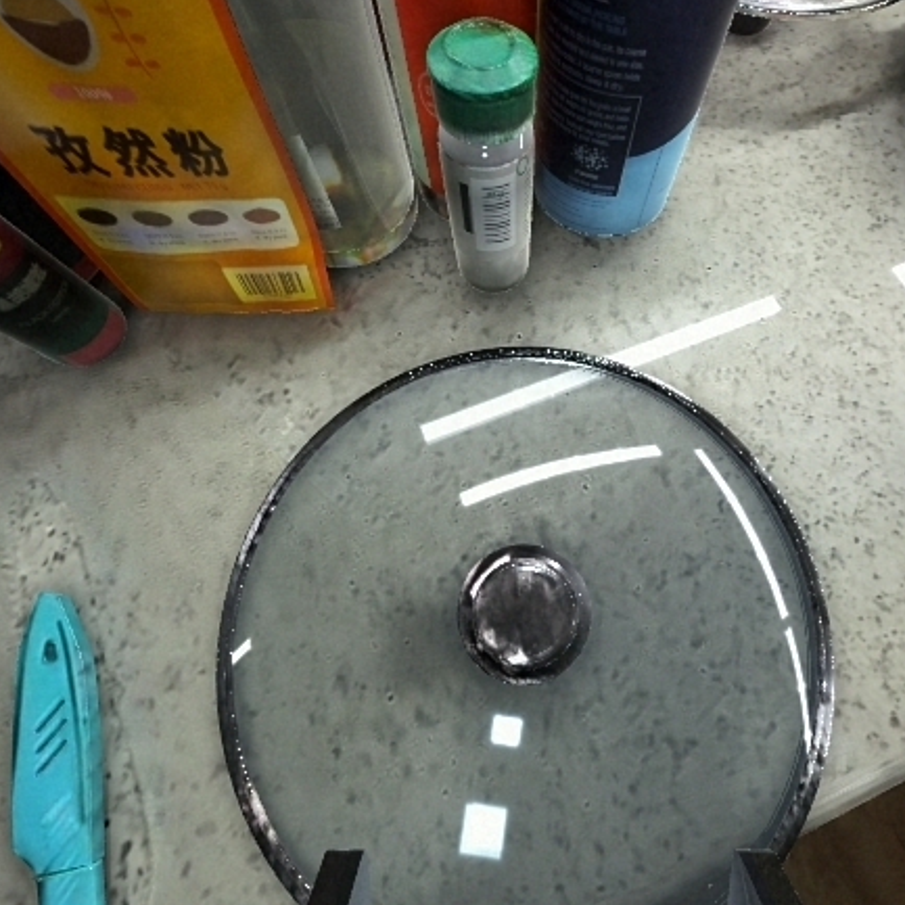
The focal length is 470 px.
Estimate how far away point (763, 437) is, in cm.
24.4
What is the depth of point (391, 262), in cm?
28.0
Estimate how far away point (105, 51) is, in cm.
15.7
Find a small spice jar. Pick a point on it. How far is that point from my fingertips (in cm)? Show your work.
Where the fingertips would meet: at (547, 846), depth: about 10.2 cm
Small spice jar: at (488, 197), depth: about 20.5 cm
Forward = object depth - fingertip depth = 20.5 - 10.2 = 10.3 cm
Right of the fingertips: about -1.8 cm
Down from the fingertips: about -19.4 cm
Straight-line distance = sqrt(forward^2 + right^2 + down^2) = sqrt(10.3^2 + (-1.8)^2 + (-19.4)^2) = 22.0 cm
